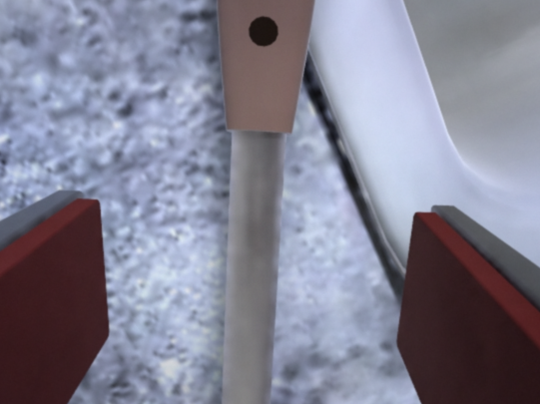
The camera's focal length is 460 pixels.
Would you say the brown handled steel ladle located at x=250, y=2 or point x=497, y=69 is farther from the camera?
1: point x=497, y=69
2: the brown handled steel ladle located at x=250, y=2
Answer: 1
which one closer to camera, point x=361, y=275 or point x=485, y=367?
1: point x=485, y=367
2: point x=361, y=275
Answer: 1
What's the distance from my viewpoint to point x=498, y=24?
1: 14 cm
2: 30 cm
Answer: 2
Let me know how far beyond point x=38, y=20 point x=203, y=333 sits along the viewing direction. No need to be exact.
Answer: 2 cm
